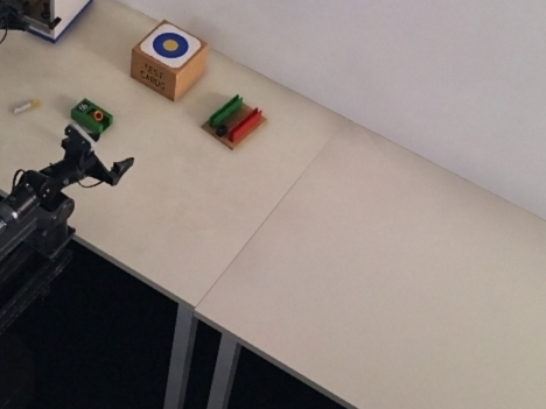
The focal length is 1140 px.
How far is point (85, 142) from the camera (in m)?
2.419
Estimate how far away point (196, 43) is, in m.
2.905
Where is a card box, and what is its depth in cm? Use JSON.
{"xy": [147, 70], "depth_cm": 289.8}
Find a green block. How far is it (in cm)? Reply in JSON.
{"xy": [86, 112], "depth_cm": 282.8}
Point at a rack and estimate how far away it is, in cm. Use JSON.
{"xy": [236, 113], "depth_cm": 288.5}
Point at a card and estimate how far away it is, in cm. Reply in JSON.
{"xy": [159, 46], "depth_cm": 289.2}
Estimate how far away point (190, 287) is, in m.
2.543
